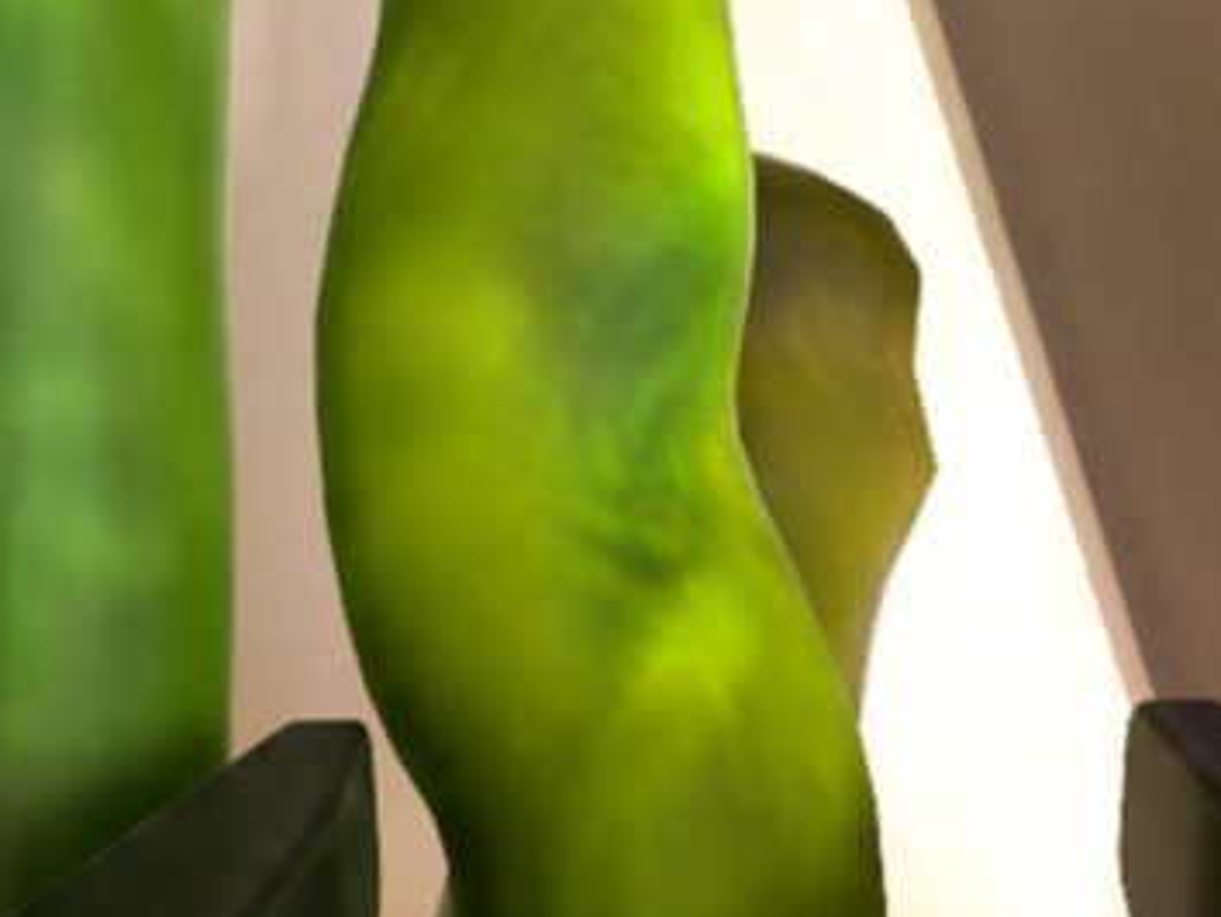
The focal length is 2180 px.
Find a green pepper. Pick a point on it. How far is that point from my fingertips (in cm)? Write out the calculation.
Where the fingertips would meet: pixel (750, 807), depth ≈ 11.4 cm
Green pepper: pixel (657, 642), depth ≈ 11.2 cm
Ahead = object depth - fingertip depth = 11.2 - 11.4 = -0.2 cm
Right of the fingertips ≈ -0.5 cm
Down from the fingertips ≈ -0.9 cm
Straight-line distance = √(ahead² + right² + down²) = √((-0.2)² + (-0.5)² + (-0.9)²) = 1.0 cm
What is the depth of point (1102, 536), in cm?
17.2
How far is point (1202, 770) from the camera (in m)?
0.099
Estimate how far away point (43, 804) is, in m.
0.113
